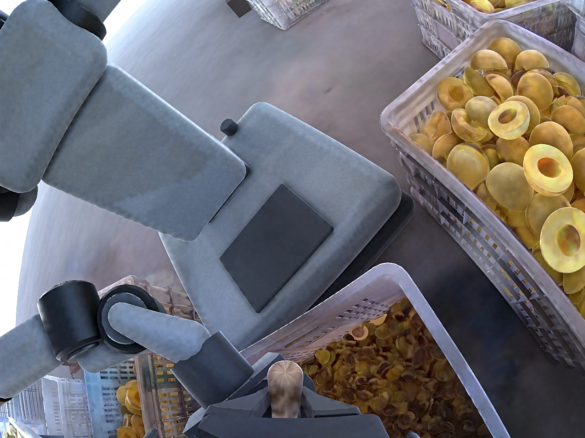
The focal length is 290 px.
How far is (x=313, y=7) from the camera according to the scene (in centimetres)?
107.3

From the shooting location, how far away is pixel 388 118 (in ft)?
1.27

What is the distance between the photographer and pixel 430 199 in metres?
0.50

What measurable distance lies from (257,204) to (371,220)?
22.8cm

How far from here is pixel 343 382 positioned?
485 millimetres

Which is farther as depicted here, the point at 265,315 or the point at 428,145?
the point at 265,315

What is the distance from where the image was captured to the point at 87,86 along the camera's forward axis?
21.5cm

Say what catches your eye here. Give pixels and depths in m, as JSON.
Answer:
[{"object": "yellow fruit", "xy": [546, 168], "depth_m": 0.249}]

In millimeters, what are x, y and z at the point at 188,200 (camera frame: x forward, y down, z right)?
(407, -28, -156)

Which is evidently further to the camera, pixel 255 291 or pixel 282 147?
pixel 282 147

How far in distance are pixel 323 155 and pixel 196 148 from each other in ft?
0.81

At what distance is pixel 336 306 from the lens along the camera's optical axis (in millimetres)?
337

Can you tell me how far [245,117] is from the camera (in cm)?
68.5

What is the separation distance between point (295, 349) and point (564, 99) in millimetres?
601

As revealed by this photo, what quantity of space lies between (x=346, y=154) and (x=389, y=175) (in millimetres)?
90

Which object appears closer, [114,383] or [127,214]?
[127,214]

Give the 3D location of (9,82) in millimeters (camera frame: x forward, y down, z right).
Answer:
(149, -128, -264)

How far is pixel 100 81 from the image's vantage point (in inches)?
9.33
